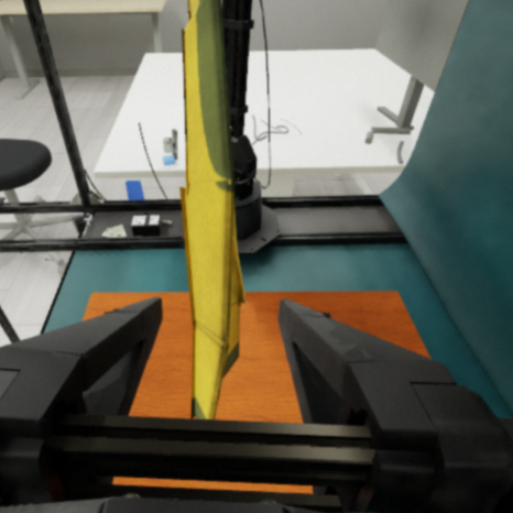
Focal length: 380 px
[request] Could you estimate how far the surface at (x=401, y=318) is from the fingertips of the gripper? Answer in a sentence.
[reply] Distance is 16.8 in.
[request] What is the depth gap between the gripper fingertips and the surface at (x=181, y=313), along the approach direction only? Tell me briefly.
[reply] 11.2 in in the pointing direction.
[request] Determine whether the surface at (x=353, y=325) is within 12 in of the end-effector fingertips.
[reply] Nope.
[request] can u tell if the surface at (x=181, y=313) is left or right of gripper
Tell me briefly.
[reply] Left, I think.
